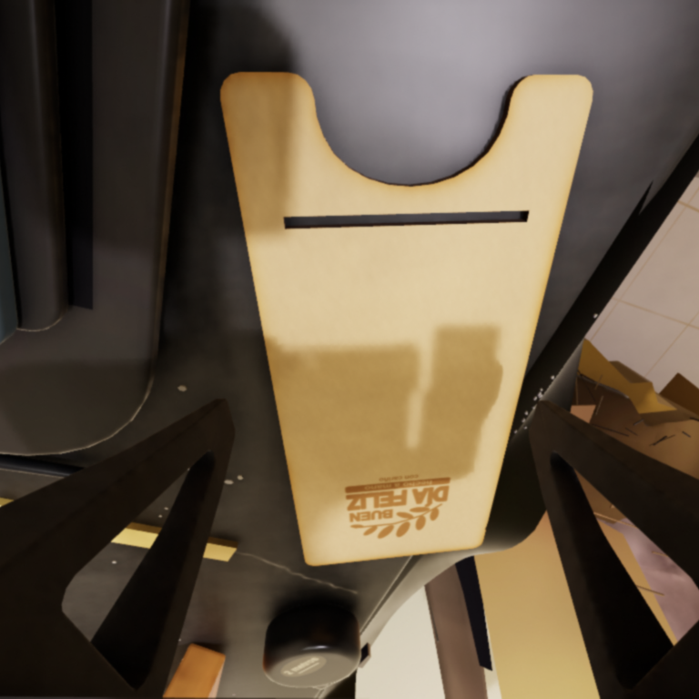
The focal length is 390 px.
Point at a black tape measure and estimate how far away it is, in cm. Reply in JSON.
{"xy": [330, 637], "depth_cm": 19.3}
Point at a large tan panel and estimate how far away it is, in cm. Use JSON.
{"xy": [436, 396], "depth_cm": 13.6}
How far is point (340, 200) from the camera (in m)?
0.098
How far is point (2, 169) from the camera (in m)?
0.067
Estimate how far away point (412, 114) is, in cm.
9.3
